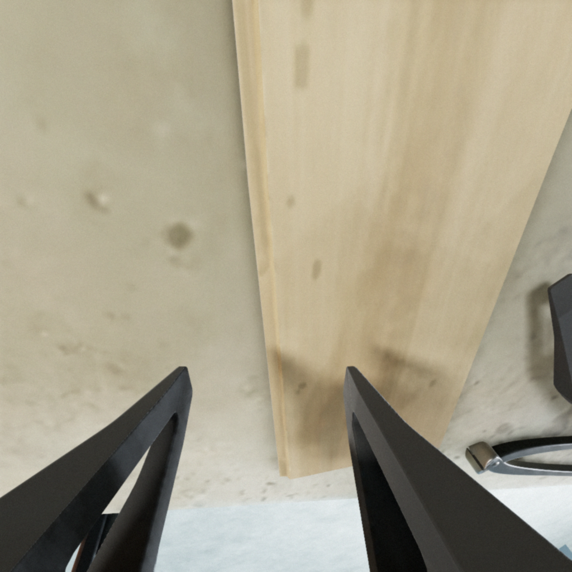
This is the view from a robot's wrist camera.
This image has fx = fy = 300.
### What's the spatial distance between point (338, 413) and point (533, 104) (centimetres)?
20.7

### Which is at a greater distance from the camera, point (395, 549) or point (449, 361)?
point (449, 361)

### Can you tell me which is farther away, point (283, 132) or point (132, 467)?
point (283, 132)

### Calculate the distance from point (283, 132) to point (449, 361). (in centimetres)
18.6

### Work out which of point (533, 104) and point (338, 413) is closer to the camera.
point (533, 104)

### Distance of point (433, 403) from the lens (centimetres)?
23.4

### For the log: distance between point (395, 549) and point (132, 467) (centimetres)?
7.0

